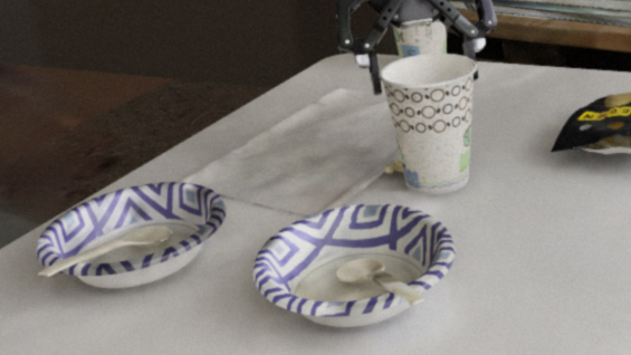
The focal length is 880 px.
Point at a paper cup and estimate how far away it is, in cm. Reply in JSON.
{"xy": [422, 130], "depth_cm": 77.9}
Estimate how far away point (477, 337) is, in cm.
60.3
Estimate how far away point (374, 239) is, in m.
0.71
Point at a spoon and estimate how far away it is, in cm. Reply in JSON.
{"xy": [370, 268], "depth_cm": 68.8}
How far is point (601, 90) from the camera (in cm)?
102.7
